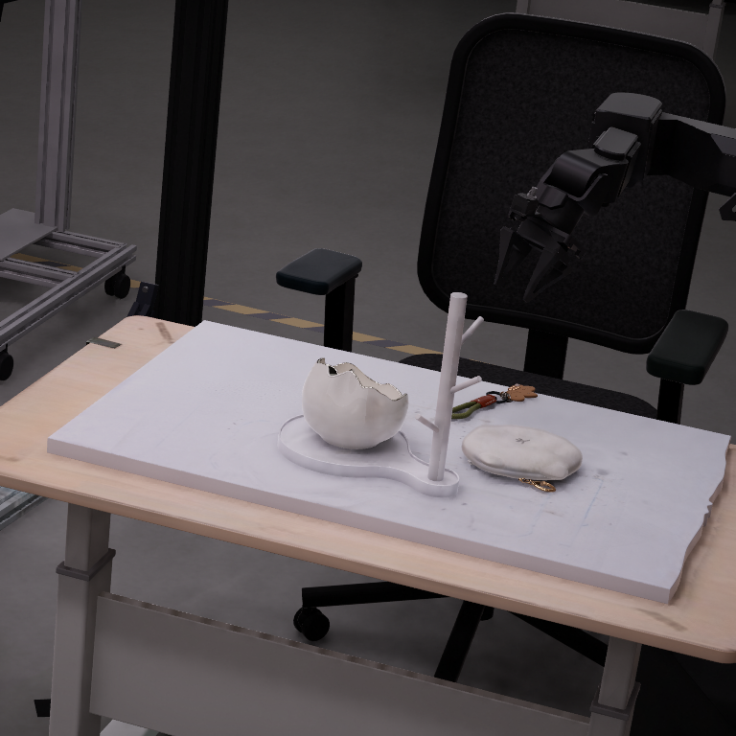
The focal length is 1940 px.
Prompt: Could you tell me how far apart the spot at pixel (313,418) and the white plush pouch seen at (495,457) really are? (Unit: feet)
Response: 0.8 ft

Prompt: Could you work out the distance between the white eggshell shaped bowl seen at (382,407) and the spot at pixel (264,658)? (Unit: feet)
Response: 1.2 ft

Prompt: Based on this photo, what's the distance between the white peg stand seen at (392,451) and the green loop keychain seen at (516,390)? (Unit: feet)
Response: 1.1 ft

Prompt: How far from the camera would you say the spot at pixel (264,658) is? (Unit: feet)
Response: 8.2 ft

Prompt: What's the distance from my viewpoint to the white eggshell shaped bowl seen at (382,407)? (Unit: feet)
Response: 7.9 ft

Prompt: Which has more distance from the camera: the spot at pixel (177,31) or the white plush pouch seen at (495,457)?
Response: the spot at pixel (177,31)

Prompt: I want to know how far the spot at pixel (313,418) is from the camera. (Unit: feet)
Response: 7.9 ft

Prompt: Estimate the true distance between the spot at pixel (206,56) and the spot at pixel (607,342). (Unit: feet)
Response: 3.6 ft

